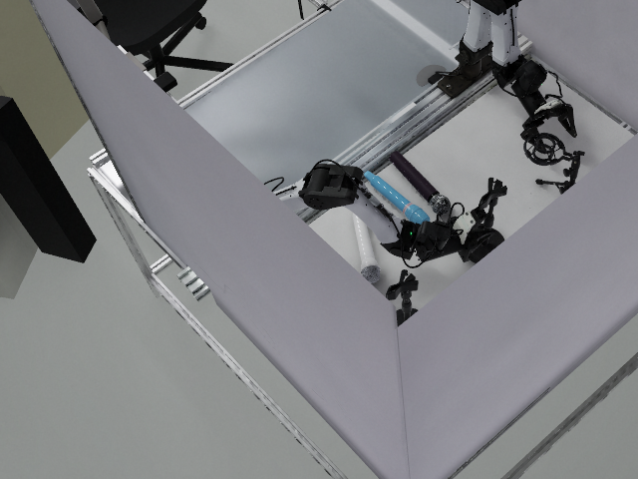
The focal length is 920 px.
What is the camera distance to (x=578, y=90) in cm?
263.5

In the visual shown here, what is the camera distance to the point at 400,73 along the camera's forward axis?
2715 millimetres

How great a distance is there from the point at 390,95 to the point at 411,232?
59.0cm

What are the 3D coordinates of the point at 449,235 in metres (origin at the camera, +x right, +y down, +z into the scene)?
(0.308, -0.011, 2.173)

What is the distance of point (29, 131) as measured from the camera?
9.442ft

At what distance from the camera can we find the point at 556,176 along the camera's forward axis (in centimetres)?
246.3

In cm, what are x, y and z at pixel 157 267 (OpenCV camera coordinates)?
(-56.0, 9.8, 317.1)

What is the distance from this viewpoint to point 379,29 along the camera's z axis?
110.92 inches

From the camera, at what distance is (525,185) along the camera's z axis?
2.459 meters

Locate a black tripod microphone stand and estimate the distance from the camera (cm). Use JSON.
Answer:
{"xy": [576, 161], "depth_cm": 224.4}

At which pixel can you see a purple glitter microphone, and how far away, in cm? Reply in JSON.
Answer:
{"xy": [430, 192], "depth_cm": 242.7}

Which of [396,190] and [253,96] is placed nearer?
[396,190]

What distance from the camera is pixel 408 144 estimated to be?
8.523 feet

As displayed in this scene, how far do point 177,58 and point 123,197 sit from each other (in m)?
1.290

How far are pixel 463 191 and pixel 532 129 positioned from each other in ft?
0.800

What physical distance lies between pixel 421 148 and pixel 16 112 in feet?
4.055

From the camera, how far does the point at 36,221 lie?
10.524 ft

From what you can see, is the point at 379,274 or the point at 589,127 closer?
the point at 379,274

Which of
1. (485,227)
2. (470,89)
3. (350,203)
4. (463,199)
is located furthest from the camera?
(470,89)

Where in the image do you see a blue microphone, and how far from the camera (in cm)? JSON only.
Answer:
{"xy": [418, 214], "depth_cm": 239.4}
